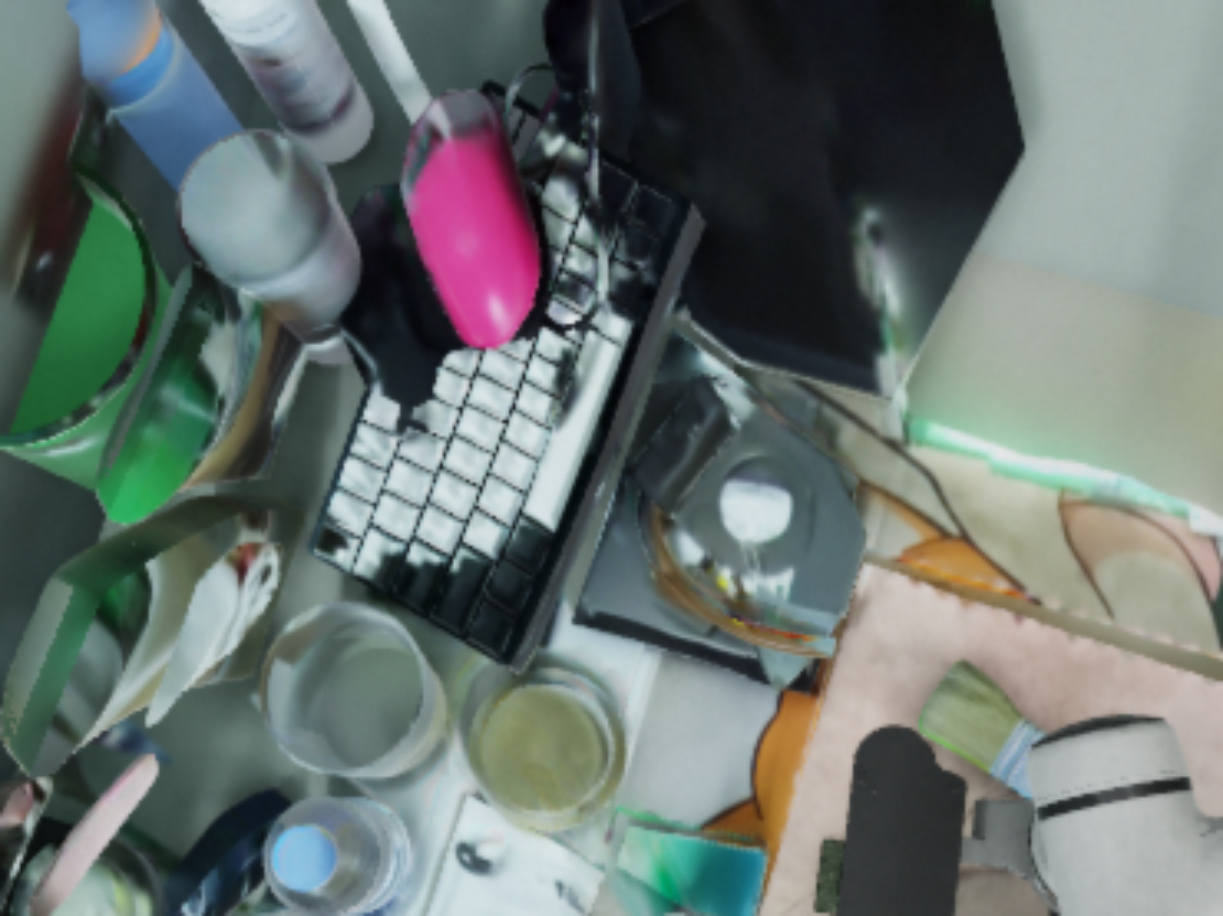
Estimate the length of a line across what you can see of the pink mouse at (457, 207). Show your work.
True size ≈ 13.0 cm
Opposite edges: (413, 124), (530, 340)
Size in the image = √((530 - 413)² + (340 - 124)²) = 246 px
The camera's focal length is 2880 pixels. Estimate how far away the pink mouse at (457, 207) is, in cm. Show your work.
Distance from the camera = focal length · true size / size in the image = 2880 · 13.0 / 246 = 152.2 cm
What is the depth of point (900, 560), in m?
1.533
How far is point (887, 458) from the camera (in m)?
1.550
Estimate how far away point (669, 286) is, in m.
1.554
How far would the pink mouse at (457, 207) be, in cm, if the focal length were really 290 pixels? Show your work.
Distance from the camera = focal length · true size / size in the image = 290 · 13.0 / 246 = 15.3 cm
